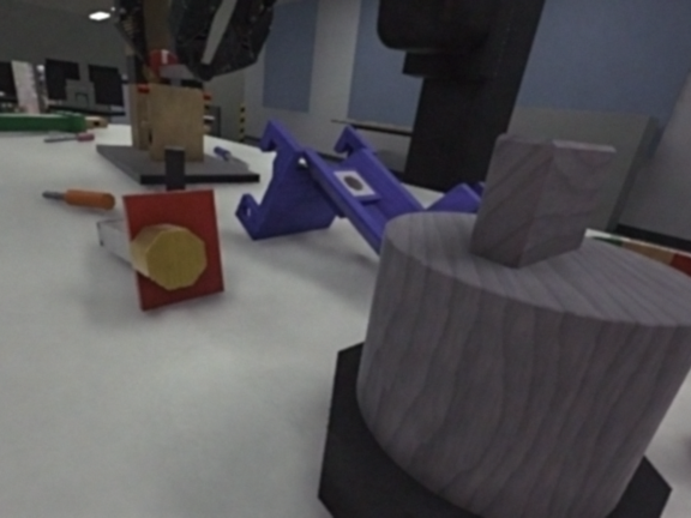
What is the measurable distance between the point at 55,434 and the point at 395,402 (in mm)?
90

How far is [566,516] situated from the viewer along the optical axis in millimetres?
69

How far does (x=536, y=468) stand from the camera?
65mm

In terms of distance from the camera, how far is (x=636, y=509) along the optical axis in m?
0.077

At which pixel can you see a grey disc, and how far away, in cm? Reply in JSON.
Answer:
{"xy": [592, 345], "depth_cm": 5.7}

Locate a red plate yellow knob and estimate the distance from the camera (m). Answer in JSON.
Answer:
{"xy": [169, 269], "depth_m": 0.138}

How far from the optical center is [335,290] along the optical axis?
0.202 metres

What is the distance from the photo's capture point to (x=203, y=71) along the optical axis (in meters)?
0.355

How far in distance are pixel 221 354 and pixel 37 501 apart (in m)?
0.065

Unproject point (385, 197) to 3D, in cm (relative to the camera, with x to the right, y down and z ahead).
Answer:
(2.4, -3.8, 24.1)

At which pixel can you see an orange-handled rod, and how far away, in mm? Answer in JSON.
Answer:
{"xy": [102, 199], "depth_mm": 258}

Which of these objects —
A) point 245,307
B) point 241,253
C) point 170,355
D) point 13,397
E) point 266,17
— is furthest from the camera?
point 266,17

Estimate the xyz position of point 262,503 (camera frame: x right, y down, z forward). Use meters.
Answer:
(-0.020, 0.057, 0.089)

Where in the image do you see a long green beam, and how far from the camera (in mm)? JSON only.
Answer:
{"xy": [5, 122], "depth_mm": 556}

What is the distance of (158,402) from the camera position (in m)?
0.112

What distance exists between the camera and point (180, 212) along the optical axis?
15.8cm

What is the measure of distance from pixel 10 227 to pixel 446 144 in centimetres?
78.7

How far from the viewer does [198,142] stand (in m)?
0.454

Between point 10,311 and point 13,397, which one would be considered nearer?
point 13,397
